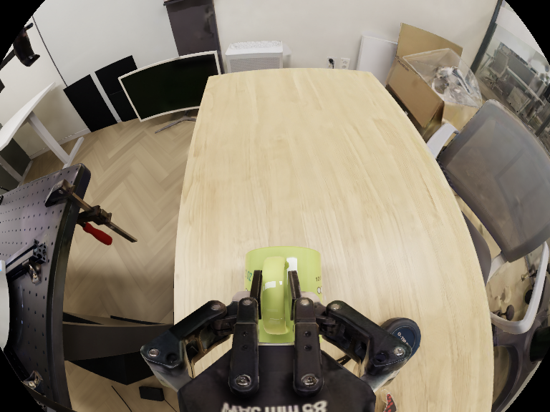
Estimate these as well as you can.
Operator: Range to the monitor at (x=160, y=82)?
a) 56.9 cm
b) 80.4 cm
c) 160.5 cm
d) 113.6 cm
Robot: d)
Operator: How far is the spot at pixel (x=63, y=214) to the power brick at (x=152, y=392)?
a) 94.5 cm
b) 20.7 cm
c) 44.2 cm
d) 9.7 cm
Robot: a)
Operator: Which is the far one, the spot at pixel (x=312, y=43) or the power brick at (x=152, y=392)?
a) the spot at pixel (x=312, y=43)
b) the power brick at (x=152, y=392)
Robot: a)
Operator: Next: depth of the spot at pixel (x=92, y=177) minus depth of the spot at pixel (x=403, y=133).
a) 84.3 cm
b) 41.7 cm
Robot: a)
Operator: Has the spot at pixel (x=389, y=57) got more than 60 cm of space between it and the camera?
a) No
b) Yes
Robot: b)
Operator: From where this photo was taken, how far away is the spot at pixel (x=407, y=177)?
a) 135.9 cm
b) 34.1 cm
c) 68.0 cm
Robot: b)
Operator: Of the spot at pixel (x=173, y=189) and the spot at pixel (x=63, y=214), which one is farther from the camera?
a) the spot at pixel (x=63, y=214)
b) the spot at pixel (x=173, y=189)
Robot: b)
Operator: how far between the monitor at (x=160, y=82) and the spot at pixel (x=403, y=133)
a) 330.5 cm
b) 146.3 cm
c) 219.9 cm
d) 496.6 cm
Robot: b)
